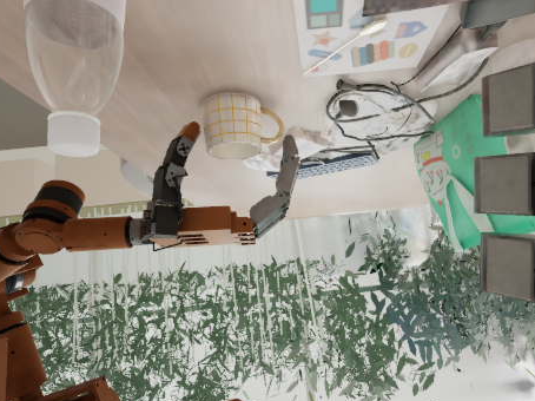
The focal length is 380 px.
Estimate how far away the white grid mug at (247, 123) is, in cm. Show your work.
True span ≈ 11.5 cm
Opposite edges: (203, 129), (281, 120)
Span in pixels = √((281 − 203)² + (129 − 120)²) = 79 px
Distance = focal length × true span / span in pixels = 380 × 11.5 / 79 = 55.3 cm
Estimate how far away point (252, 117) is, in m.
0.551
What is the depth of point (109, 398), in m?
0.757
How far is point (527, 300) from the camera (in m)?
0.168
